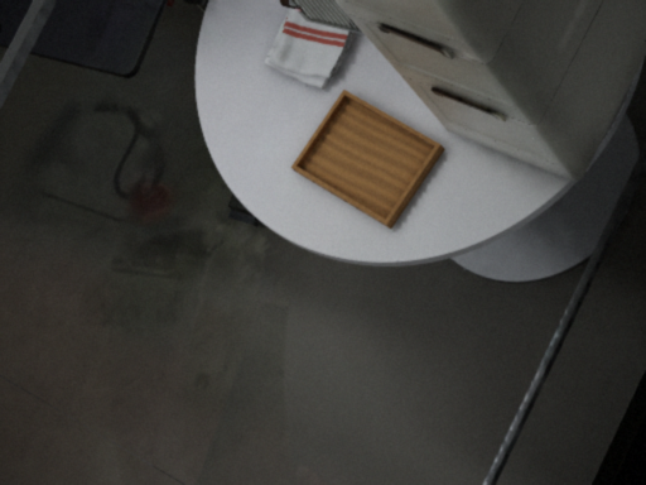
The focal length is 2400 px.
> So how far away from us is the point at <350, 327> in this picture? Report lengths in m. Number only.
5.24
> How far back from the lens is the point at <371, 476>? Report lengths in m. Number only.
5.11
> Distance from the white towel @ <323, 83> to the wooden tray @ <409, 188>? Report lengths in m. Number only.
0.30
